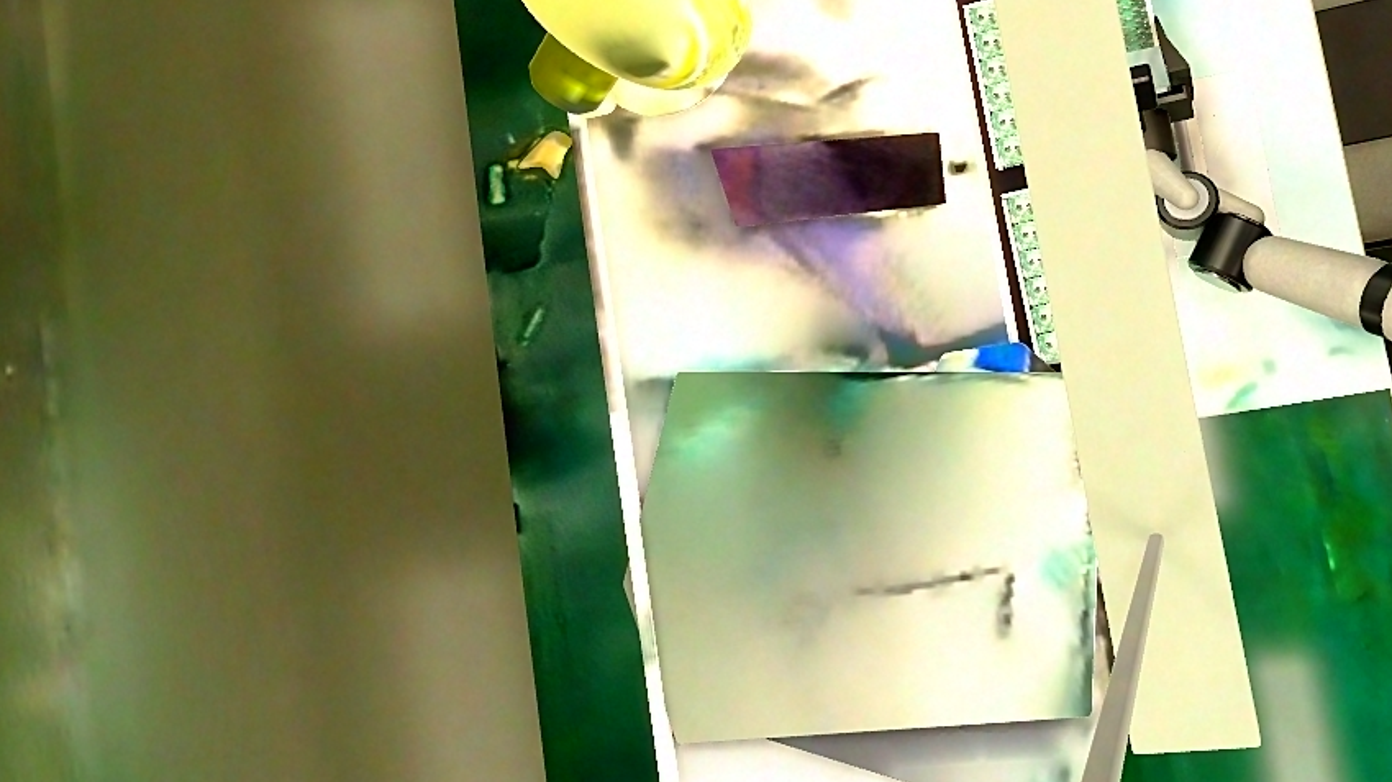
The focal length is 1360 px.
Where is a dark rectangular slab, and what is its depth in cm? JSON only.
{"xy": [815, 186], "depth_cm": 120.5}
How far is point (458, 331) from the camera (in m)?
2.667
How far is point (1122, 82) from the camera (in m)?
0.809
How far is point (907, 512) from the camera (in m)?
1.154
